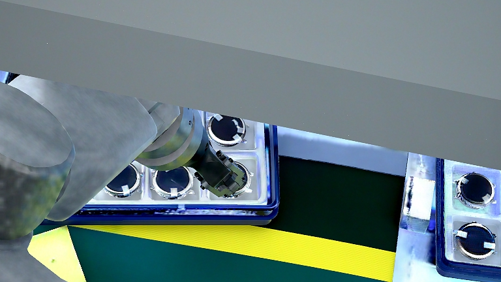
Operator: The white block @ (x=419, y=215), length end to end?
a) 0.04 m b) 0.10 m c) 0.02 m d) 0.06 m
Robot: d
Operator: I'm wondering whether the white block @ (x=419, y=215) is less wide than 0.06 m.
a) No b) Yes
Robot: b
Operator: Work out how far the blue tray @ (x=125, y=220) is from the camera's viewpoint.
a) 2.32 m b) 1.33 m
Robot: b
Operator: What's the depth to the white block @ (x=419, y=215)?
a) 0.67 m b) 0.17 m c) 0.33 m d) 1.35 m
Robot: d
